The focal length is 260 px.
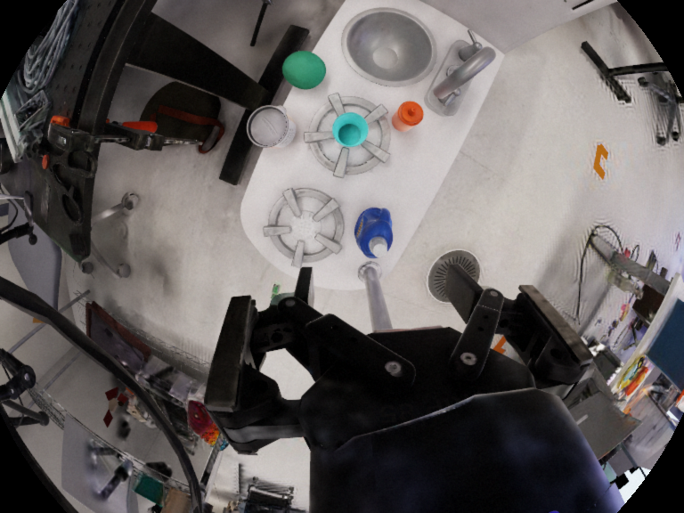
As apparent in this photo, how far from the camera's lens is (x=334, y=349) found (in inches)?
3.28

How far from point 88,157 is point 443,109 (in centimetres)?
48.3

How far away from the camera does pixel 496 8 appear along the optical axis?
0.698 feet

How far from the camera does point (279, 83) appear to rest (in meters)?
0.699

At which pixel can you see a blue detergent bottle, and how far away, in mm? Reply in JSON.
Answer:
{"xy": [363, 228], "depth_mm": 365}

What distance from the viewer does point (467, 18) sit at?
0.907 ft

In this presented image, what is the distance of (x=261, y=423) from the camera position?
6.4 cm

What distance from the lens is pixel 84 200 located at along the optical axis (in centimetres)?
17.9

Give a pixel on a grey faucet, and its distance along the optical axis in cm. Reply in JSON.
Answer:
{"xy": [458, 77], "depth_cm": 22.5}

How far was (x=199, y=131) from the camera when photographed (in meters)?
0.731

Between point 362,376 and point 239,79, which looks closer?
point 362,376

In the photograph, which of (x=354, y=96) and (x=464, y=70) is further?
(x=354, y=96)

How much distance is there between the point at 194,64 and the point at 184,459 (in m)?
0.530

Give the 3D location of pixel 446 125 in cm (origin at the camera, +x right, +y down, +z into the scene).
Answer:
(17.8, -22.3, 37.7)

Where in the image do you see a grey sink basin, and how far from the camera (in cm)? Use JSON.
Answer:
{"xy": [408, 55], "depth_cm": 37.5}

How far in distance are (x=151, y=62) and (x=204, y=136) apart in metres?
0.578

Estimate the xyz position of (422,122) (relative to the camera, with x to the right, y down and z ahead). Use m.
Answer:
(0.134, -0.223, 0.378)

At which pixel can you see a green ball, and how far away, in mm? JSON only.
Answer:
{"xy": [305, 71], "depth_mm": 303}

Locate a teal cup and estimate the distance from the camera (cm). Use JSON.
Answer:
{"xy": [350, 131], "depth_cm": 37.5}

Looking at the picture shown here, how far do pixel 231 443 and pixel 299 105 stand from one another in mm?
437

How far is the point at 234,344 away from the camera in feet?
0.264

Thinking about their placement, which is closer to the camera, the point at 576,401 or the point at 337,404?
the point at 337,404
